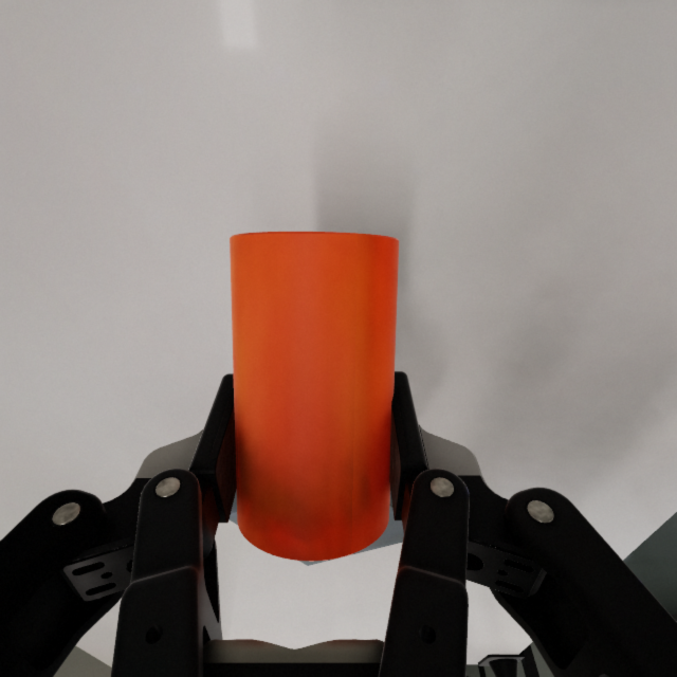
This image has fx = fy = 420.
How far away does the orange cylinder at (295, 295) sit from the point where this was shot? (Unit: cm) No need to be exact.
9 cm
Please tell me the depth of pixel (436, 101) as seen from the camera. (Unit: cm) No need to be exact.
17 cm
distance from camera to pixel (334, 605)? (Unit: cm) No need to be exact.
59 cm
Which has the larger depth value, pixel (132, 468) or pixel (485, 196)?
pixel (132, 468)
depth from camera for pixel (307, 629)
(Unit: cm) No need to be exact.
67 cm
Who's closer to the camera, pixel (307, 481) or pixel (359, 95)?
pixel (307, 481)
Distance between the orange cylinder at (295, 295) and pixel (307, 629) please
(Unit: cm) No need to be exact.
75 cm
